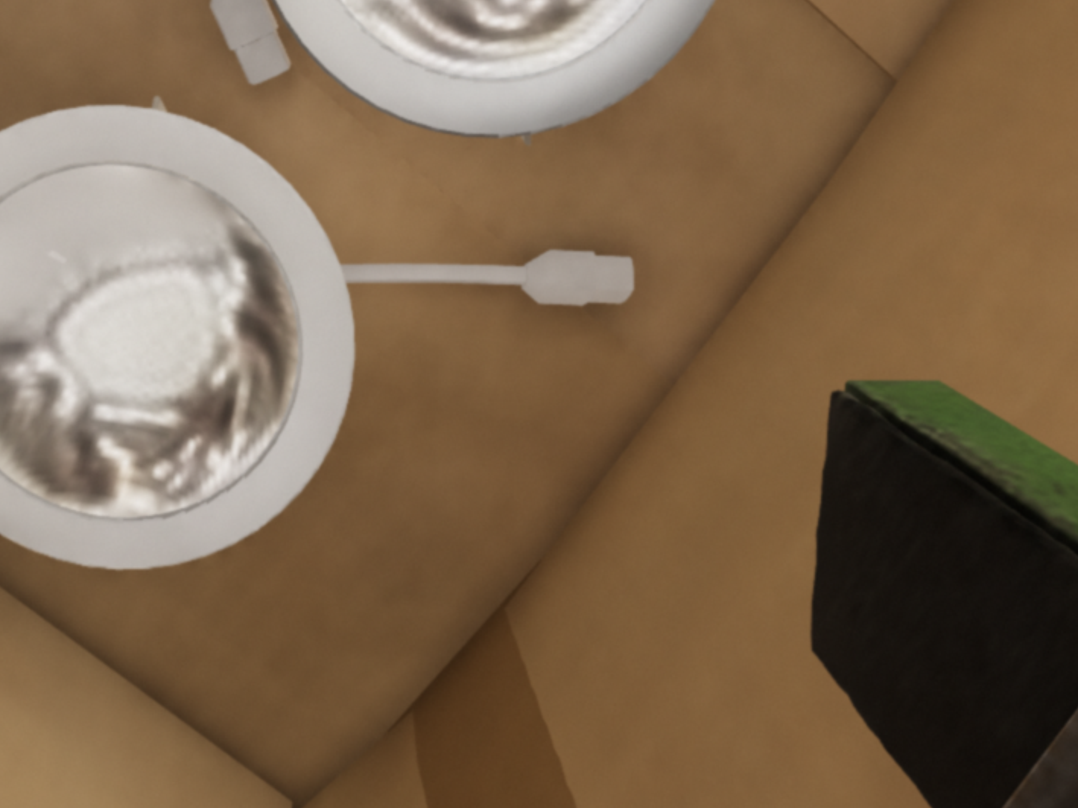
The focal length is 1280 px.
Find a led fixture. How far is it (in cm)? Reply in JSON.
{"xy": [98, 378], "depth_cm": 19.6}
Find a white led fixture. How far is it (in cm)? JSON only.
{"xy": [265, 54], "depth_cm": 21.5}
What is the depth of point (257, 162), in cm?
17.2
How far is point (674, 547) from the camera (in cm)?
20.0
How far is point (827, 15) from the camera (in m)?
0.218
